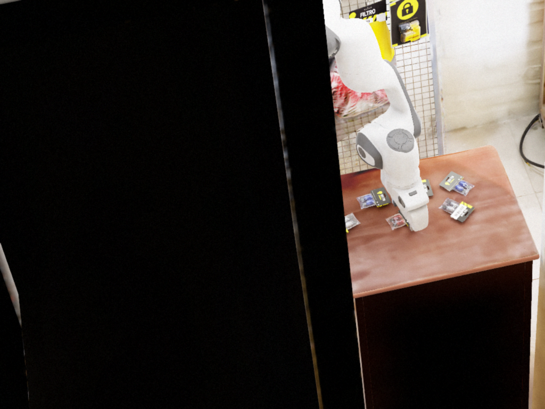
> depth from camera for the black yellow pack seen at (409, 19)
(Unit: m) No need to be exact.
About 5.1 m.
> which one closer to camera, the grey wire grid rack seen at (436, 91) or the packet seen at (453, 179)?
The packet.
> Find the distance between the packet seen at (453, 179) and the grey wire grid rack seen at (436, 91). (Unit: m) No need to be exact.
About 0.9 m.
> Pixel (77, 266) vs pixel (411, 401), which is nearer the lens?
Pixel (77, 266).
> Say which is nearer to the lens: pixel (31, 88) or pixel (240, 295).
Pixel (31, 88).
